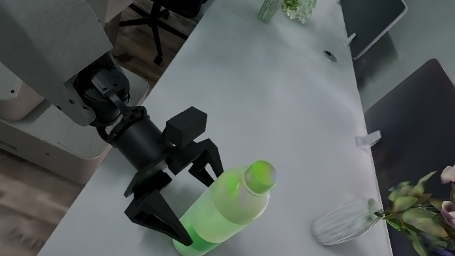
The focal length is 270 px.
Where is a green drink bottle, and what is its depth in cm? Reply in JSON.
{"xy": [233, 200], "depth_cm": 27.5}
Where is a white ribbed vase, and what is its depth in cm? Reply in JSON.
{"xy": [337, 226], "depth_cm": 47.4}
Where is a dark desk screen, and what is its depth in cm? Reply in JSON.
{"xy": [377, 16], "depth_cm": 111.9}
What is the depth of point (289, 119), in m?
0.71
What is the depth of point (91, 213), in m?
0.37
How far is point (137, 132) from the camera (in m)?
0.34
